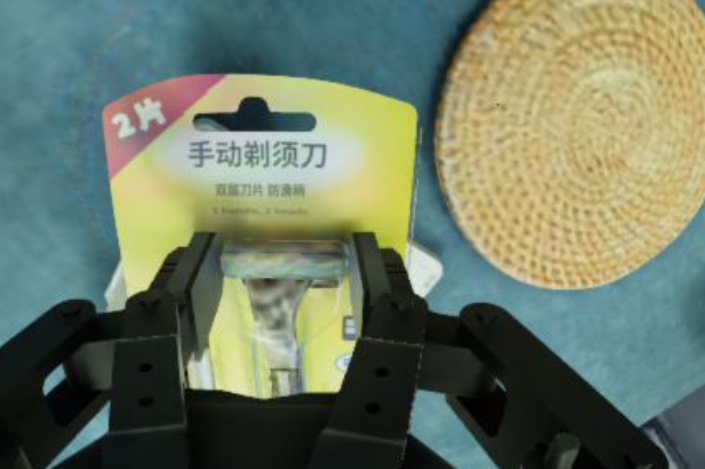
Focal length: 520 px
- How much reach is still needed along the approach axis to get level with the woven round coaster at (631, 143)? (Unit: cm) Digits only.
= 6.6
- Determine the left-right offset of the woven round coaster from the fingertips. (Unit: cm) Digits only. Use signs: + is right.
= 15.5
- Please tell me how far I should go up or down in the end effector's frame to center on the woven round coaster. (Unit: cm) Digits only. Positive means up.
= 2.4
